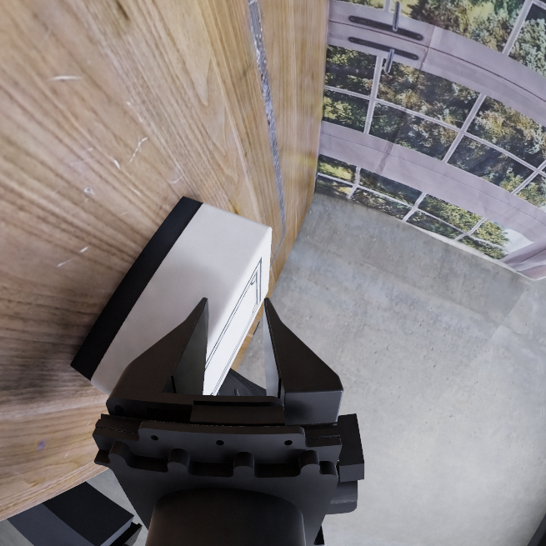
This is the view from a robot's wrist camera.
Between the spot at pixel (441, 271) and the spot at pixel (79, 460), the lens is nearest to the spot at pixel (79, 460).
From the camera's viewpoint, the closer of the spot at pixel (309, 149) and the spot at pixel (380, 382) is the spot at pixel (309, 149).
The spot at pixel (523, 164) is at a depth of 49 cm.
Of the spot at pixel (93, 349) and the spot at pixel (293, 429), the camera is closer to the spot at pixel (293, 429).
